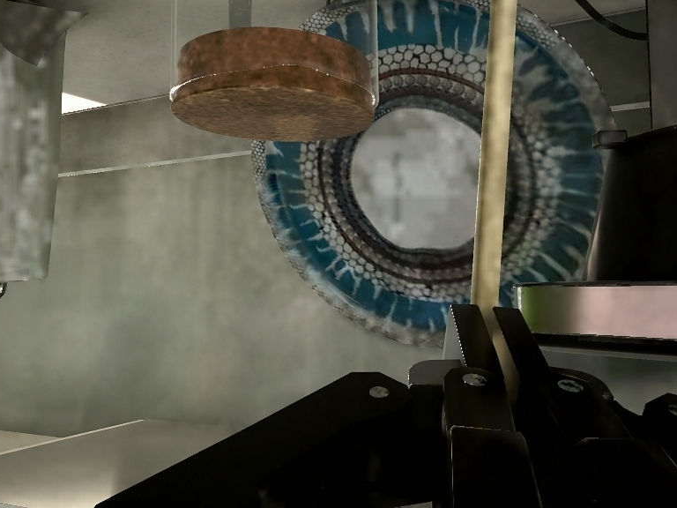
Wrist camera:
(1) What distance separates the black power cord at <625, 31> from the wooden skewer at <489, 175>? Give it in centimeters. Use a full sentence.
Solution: The straight-line distance between the black power cord at <625, 31> and the wooden skewer at <489, 175> is 51.1 centimeters.
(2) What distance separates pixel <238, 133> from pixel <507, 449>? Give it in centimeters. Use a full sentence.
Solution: The straight-line distance between pixel <238, 133> and pixel <507, 449> is 33.8 centimeters.
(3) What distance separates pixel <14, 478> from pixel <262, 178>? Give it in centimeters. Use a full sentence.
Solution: The straight-line distance between pixel <14, 478> and pixel <262, 178> is 42.4 centimeters.
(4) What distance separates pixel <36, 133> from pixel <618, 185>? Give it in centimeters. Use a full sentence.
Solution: The straight-line distance between pixel <36, 133> and pixel <618, 185> is 57.7 centimeters.
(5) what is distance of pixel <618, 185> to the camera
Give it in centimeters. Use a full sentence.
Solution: Relative to the camera, pixel <618, 185> sits at a depth of 35.4 centimeters.
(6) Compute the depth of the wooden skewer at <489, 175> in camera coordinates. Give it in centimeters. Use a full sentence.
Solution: The wooden skewer at <489, 175> lies at roughly 16.0 centimeters from the camera.
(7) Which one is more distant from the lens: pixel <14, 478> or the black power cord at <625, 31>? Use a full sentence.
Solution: Out of pixel <14, 478> and the black power cord at <625, 31>, the one further from the camera is pixel <14, 478>.
